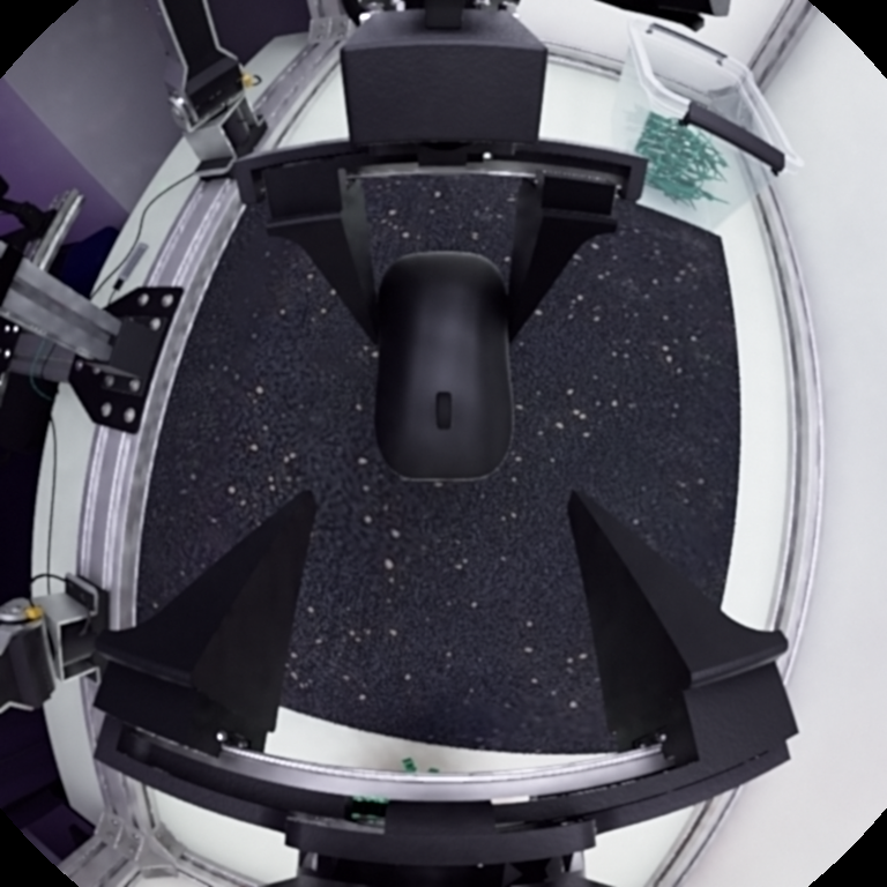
1. What's the distance between the gripper's fingertips and the computer mouse at 467,415?
5.0 cm
2. For alignment with the point at 496,656, what lateral step should the arm take?
right by 4.6 cm
3. From the wrist camera view, how far is the point at 725,357 from the fingertips?
39.0 cm
